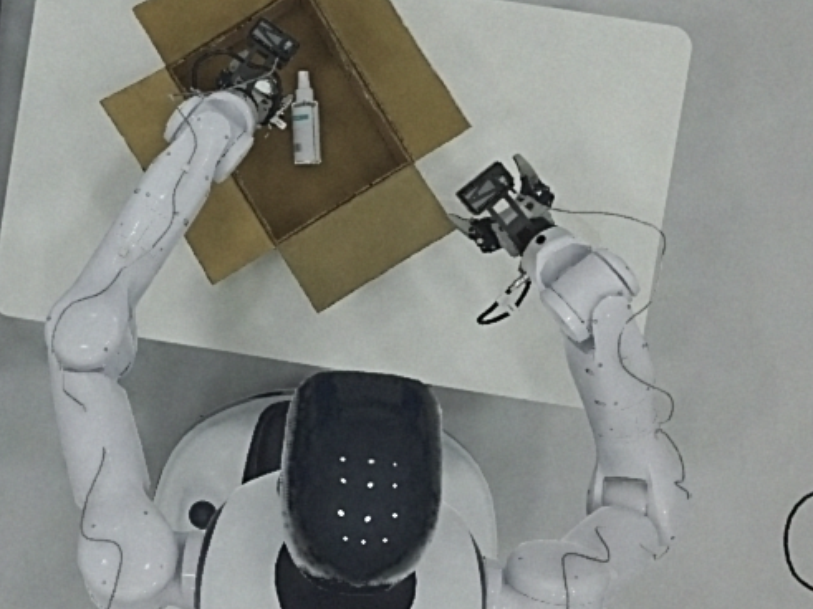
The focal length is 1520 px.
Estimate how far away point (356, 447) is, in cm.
139.9
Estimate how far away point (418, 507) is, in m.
1.389
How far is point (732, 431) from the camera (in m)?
2.885
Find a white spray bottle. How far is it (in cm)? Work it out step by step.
Position in the image: (305, 154)
Edge pixels: (303, 71), (307, 163)
Apparent span = sqrt((307 - 303)^2 + (163 - 71)^2) = 92 px
Physical span: about 14.0 cm
Depth = focal length * physical span / apparent span = 1520 * 14.0 / 92 = 231.3 cm
